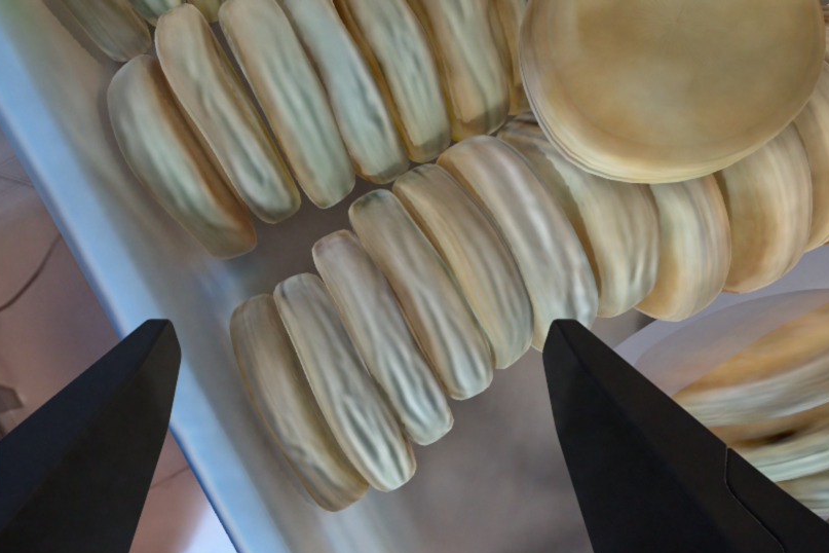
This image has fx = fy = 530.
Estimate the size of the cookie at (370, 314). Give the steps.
Actual span ≈ 9.6 cm
Edges: (328, 234), (436, 439)
Span in pixels = √((436 − 328)² + (439 − 234)²) = 232 px
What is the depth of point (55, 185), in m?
0.176
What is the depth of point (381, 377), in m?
0.196
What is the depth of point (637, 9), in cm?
17.6
